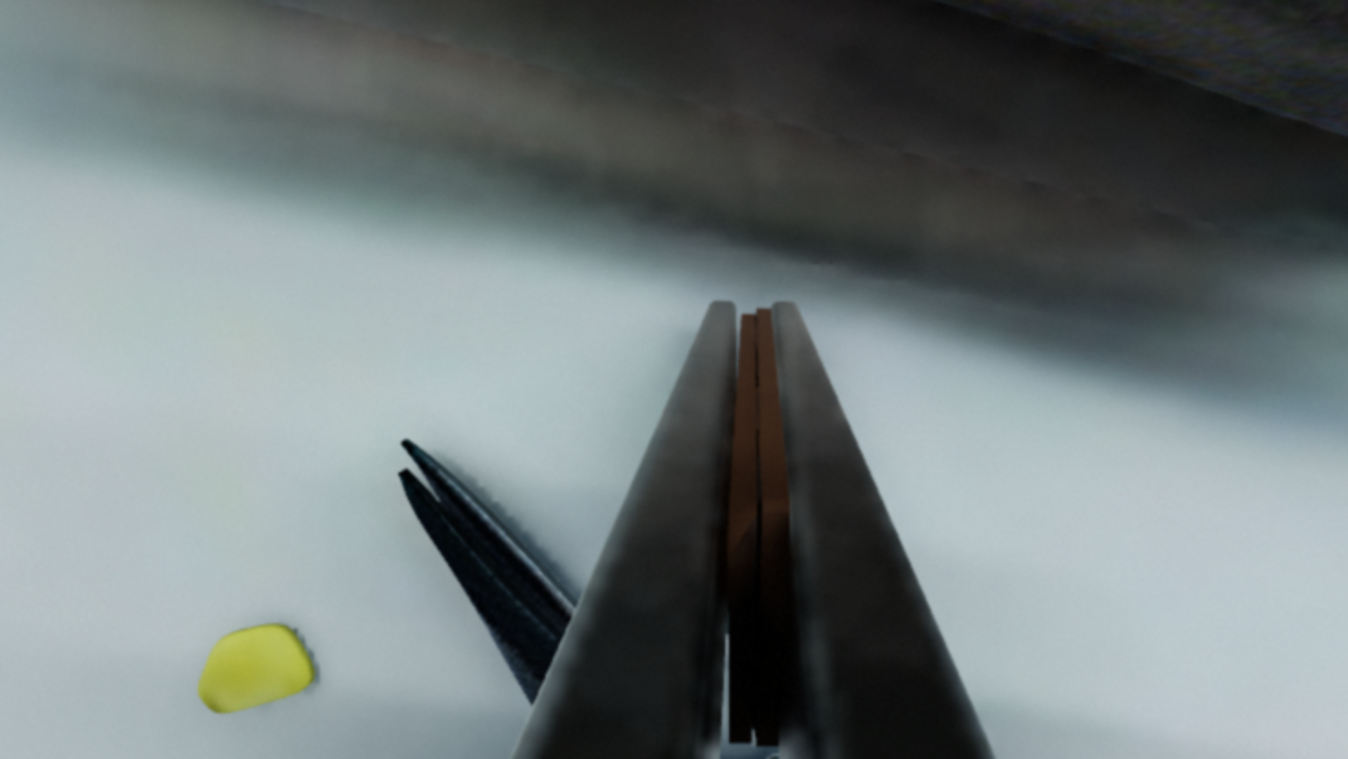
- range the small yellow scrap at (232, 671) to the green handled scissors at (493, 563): 0.05 meters
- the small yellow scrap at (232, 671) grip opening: 0.02 meters
